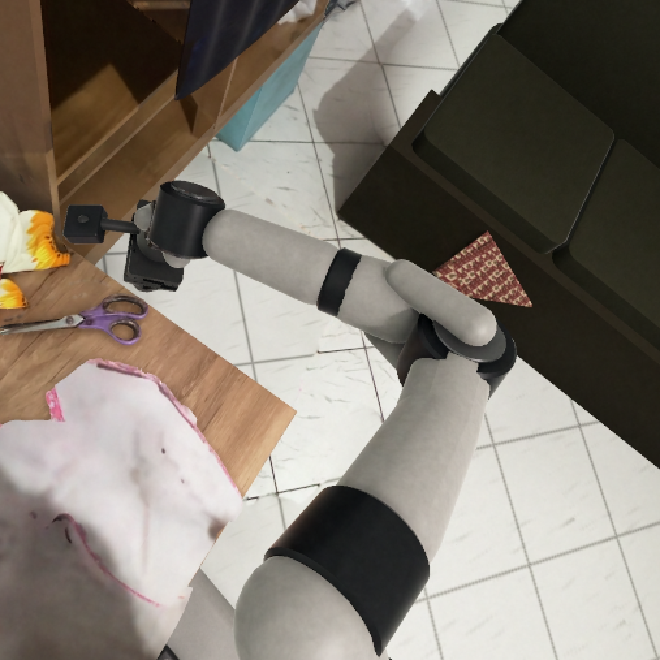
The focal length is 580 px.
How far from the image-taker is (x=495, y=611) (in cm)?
182.7

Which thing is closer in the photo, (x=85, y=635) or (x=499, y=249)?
(x=85, y=635)

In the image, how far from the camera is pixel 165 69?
1.05 m

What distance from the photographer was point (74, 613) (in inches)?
29.59

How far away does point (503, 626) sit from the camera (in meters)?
1.82

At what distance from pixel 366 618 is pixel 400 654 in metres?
1.57

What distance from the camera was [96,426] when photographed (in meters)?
0.83

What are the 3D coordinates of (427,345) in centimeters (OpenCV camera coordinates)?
(7.9, 1.3, 48.0)

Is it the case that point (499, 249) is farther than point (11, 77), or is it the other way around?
point (499, 249)

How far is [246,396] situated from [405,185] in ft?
3.64

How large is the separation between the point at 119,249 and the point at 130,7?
2.672 ft

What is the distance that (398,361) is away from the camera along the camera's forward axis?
1.742ft

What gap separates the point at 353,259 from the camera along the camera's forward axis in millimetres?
530

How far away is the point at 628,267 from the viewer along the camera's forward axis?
182.0 centimetres

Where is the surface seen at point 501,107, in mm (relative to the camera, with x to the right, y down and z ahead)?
(533, -692, 1846)

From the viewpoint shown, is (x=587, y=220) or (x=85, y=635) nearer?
(x=85, y=635)

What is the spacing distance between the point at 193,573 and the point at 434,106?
1.56m
